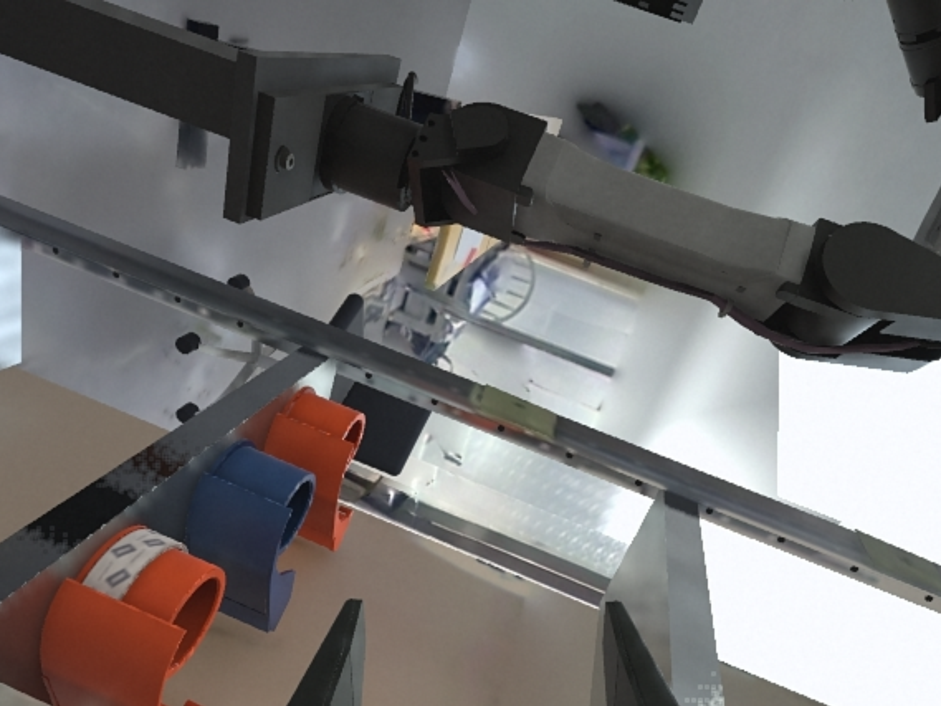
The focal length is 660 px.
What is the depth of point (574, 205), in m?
0.443
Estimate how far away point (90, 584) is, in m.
0.383
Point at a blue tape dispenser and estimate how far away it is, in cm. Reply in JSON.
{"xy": [237, 528], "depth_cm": 48.6}
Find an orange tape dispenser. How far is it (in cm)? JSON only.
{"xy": [96, 675], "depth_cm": 37.2}
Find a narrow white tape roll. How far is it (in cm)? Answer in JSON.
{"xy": [119, 571], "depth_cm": 38.9}
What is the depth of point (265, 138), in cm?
38.6
